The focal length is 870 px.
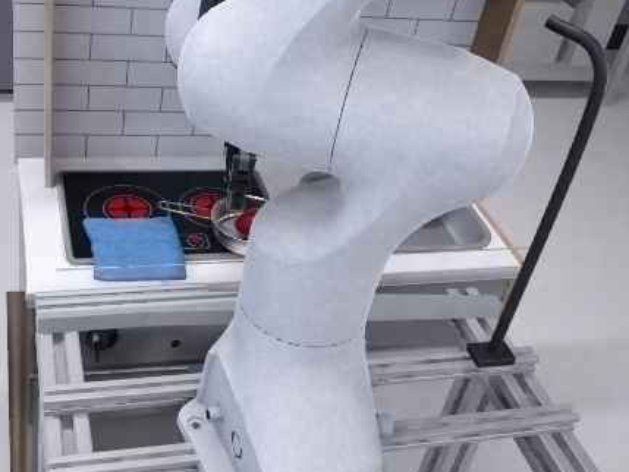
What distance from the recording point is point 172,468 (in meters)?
0.758

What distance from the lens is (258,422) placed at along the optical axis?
707 mm

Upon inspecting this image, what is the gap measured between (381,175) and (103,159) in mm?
694

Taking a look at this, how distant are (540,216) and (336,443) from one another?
1.722 m

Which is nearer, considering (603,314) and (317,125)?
(317,125)

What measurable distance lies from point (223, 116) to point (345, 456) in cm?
29.3

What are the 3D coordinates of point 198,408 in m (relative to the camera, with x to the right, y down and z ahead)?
(-0.106, 0.157, 0.798)

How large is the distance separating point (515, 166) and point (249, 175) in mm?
437

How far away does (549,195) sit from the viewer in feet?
7.912

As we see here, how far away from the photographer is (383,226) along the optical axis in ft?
2.046

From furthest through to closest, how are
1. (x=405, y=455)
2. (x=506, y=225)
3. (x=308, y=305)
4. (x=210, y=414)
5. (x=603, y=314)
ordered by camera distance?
1. (x=506, y=225)
2. (x=603, y=314)
3. (x=405, y=455)
4. (x=210, y=414)
5. (x=308, y=305)

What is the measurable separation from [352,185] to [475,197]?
85 millimetres

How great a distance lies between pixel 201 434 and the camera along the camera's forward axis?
2.544ft

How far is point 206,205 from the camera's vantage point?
115.0 centimetres

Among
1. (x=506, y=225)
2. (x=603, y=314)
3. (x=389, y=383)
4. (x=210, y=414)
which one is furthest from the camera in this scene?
(x=506, y=225)

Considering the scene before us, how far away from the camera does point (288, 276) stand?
0.663m

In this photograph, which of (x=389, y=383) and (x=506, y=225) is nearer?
(x=389, y=383)

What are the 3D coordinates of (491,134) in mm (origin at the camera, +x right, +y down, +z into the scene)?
(115, -67, 577)

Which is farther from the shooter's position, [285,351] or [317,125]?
[285,351]

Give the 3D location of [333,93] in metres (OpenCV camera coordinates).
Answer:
(0.013, -0.095, 0.577)

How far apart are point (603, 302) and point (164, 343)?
1.292 meters

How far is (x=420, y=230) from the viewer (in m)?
1.299

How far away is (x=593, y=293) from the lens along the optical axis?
2085mm
